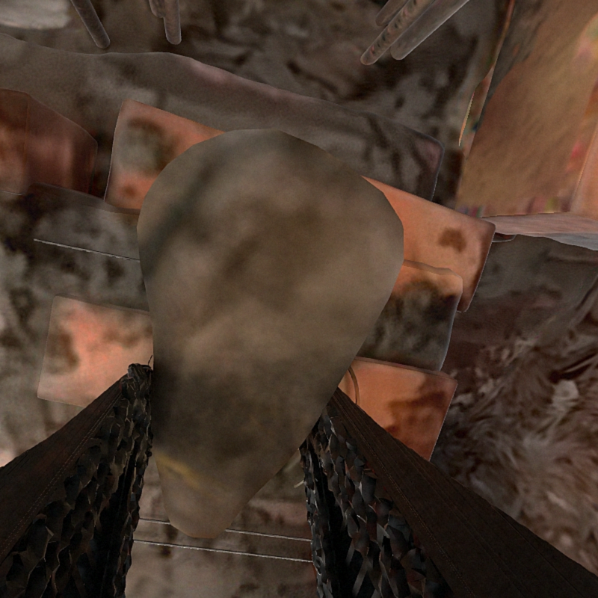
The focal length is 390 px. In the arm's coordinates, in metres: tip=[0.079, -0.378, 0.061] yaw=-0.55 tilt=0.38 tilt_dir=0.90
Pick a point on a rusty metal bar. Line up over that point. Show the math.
Rusty metal bar: at (90, 13)
Spot straight below the gripper: (222, 339)
Gap right in the image ≈ -0.068 m
Gap up in the image ≈ 0.151 m
Image right, in the arm's axes = (cos(yaw), sin(yaw)) = (cos(-0.55), sin(-0.55)) = (0.853, -0.523)
Image up, in the arm's axes = (-sin(yaw), cos(yaw)) = (0.523, 0.853)
Move = gap right × image right + gap up × image up = -0.068 × (0.853, -0.523) + 0.151 × (0.523, 0.853) = (0.021, 0.164) m
Goal = tip + move = (0.079, -0.378) + (0.021, 0.164) = (0.100, -0.214) m
Length of the move = √(0.021² + 0.164²) = 0.165 m
Lined up to begin with (within 0.02 m)? 0.165 ≥ 0.02, so no
